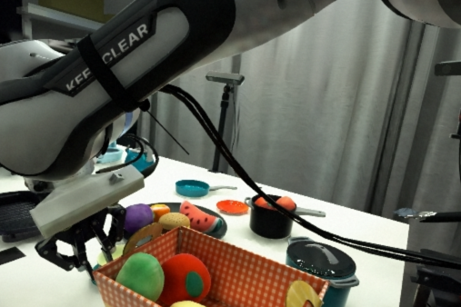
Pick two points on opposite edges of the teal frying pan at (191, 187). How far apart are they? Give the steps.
True size ≈ 21.0 cm
Edges: (175, 188), (237, 188)
Apparent size = 237 - 175 = 62 px
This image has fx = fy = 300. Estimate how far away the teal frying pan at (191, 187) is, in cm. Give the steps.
Distance from the camera = focal length * true size / apparent size = 300 * 21.0 / 62 = 101.6 cm
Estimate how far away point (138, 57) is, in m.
0.23
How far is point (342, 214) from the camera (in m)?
0.93
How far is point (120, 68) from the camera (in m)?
0.23
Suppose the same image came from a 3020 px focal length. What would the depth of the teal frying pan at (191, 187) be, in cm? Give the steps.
Distance from the camera = focal length * true size / apparent size = 3020 * 21.0 / 62 = 1022.9 cm
